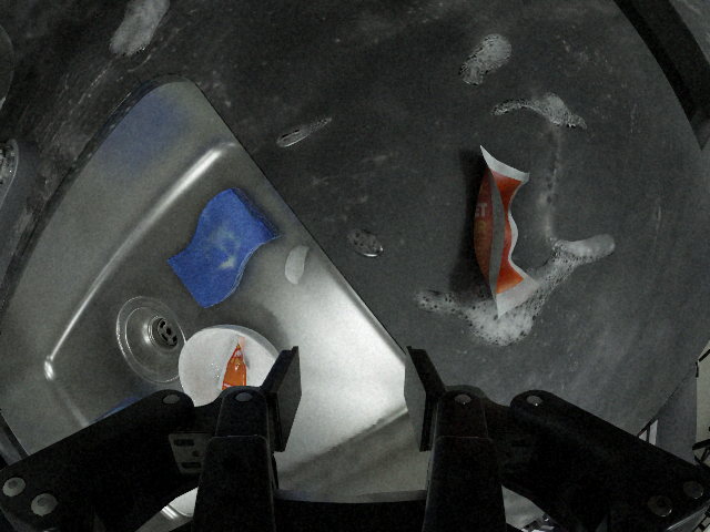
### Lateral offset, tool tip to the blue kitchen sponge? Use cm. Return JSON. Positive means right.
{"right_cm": -13.7}

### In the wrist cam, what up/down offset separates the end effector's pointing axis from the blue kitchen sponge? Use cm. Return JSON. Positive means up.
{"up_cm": 3.3}

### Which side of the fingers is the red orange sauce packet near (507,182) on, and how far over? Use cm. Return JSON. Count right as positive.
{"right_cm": 8.4}

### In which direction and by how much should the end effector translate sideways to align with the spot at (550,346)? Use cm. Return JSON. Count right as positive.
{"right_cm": 12.7}

